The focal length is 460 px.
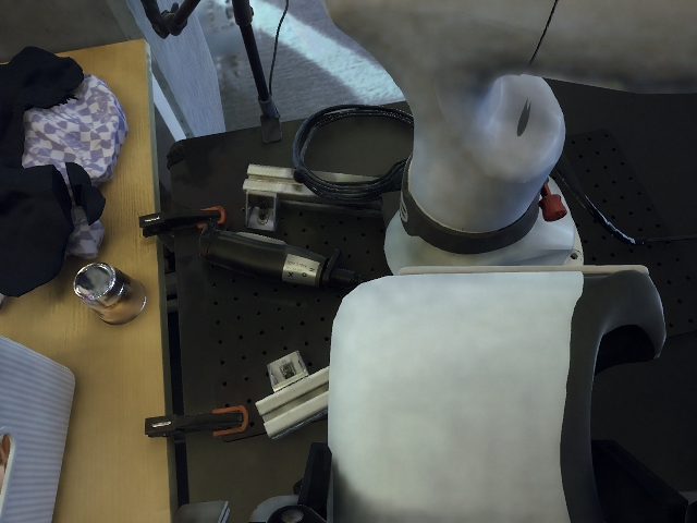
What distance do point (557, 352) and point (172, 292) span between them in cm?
104.7

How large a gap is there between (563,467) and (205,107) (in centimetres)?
138.8

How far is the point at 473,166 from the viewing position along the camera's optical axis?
1.030 feet

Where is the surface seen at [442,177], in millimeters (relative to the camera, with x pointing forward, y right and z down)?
(344, 70, -63)

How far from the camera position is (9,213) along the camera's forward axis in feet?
1.870

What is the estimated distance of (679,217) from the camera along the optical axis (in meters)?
0.631

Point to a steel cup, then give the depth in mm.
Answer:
(105, 280), 536 mm

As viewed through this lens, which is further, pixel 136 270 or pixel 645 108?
pixel 645 108

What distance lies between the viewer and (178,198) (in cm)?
66.3

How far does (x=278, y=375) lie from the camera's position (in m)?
0.535

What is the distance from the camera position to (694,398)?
1.751 ft

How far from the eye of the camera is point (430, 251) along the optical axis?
1.458 ft

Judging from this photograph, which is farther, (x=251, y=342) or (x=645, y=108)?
(x=645, y=108)

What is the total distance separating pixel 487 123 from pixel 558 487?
8.95 inches

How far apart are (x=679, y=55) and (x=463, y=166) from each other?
133 mm

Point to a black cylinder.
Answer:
[243, 256]

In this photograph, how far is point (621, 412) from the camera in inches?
20.84

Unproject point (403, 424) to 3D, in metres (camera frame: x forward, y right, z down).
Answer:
(0.129, 0.015, 0.045)

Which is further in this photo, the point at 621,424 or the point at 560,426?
the point at 621,424
